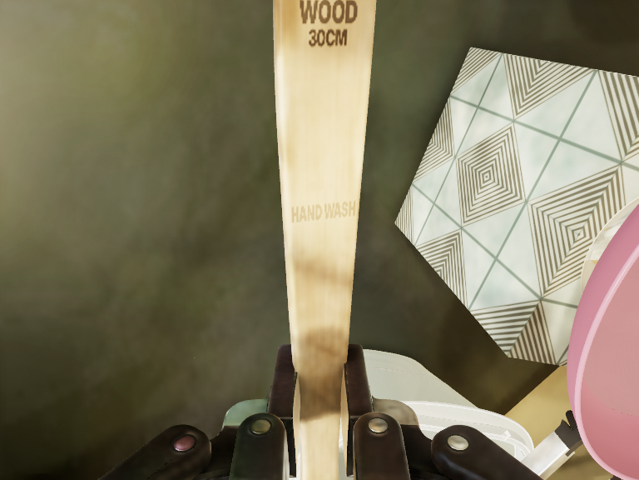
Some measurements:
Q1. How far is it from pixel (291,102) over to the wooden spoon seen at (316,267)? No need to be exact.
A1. 2 in

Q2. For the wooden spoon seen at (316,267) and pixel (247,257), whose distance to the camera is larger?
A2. pixel (247,257)

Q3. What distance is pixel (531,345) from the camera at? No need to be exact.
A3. 8 in

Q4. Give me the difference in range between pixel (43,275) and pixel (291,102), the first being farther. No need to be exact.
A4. 6 in

